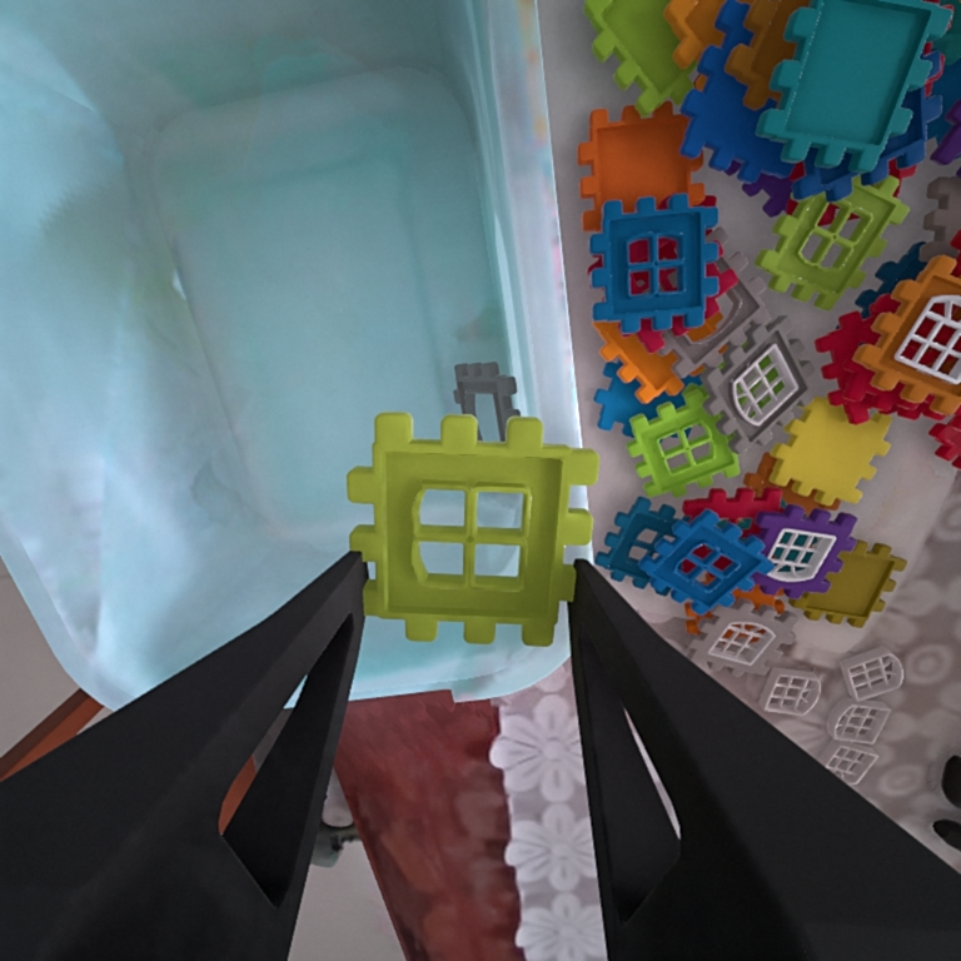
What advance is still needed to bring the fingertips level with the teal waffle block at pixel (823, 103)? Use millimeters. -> Roughly 146 mm
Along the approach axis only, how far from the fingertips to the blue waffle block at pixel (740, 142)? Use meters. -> Roughly 0.161 m
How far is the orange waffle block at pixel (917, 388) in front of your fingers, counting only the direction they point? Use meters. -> Roughly 0.116 m
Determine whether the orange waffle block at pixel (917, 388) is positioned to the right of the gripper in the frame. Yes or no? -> Yes
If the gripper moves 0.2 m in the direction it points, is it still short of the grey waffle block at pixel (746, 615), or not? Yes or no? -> No
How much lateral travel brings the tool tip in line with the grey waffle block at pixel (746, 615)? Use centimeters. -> Right 15.6 cm
